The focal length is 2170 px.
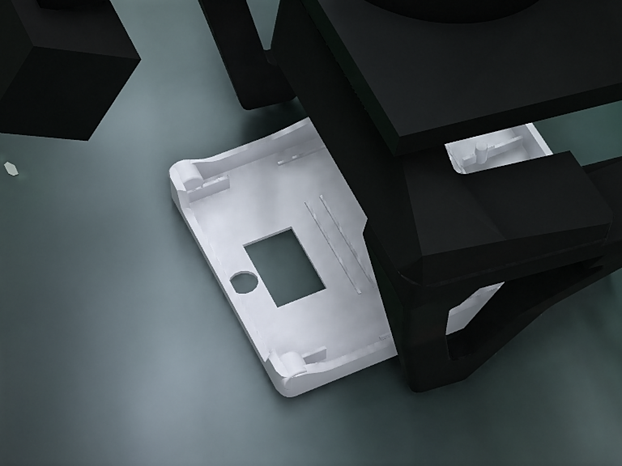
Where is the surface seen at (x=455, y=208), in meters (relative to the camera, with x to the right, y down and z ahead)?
(0.028, -0.005, 0.421)

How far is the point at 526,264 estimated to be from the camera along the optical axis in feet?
1.414

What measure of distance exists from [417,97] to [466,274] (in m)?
0.037

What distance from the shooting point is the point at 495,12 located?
1.412 feet

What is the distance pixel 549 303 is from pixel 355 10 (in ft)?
0.287

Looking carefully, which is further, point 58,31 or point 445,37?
point 445,37

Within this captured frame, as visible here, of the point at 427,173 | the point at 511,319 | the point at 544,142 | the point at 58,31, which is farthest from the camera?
the point at 544,142

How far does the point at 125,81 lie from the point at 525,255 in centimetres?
8.6

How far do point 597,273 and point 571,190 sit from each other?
29 mm

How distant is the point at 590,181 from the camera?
44.0cm

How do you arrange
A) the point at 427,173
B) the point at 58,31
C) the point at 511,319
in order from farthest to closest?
1. the point at 511,319
2. the point at 427,173
3. the point at 58,31

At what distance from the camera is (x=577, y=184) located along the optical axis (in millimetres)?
439

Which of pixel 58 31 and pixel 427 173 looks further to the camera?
pixel 427 173

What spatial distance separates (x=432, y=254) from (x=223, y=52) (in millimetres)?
126

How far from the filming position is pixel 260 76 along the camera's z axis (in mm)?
536

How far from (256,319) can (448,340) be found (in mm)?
48

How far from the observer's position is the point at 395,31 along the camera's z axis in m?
0.426

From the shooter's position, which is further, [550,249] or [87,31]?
[550,249]

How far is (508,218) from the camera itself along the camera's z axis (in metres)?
0.430

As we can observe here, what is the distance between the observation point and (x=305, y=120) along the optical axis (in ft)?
1.757

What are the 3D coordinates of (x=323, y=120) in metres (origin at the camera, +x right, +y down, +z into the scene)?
(0.003, -0.023, 0.442)

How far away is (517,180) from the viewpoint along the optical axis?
437mm

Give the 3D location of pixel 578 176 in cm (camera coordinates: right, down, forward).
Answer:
(5.4, -1.1, 44.0)
